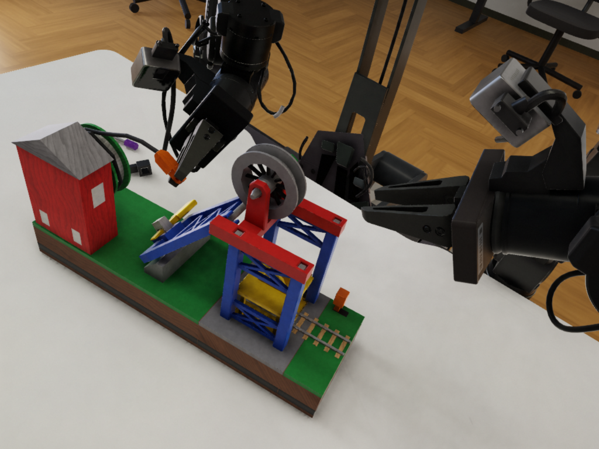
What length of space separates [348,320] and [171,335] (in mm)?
201

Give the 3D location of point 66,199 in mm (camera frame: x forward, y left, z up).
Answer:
(488, 242, 26)

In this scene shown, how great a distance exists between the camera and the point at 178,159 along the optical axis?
50.2 cm

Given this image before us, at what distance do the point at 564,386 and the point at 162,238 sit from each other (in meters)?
0.522

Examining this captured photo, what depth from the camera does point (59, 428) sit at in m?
0.442

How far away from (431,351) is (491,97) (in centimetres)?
39.2

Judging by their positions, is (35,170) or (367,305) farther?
(367,305)

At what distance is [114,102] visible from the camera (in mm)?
856

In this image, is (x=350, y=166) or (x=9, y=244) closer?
(x=9, y=244)

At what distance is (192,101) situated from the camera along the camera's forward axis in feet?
1.682

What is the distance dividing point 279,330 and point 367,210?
0.555ft

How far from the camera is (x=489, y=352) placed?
602 mm

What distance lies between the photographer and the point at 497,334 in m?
0.627

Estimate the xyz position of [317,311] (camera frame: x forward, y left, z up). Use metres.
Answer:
(0.532, -0.021, -0.099)

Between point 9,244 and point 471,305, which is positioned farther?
point 471,305

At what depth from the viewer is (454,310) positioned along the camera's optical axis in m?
0.643

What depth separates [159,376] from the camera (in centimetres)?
49.7
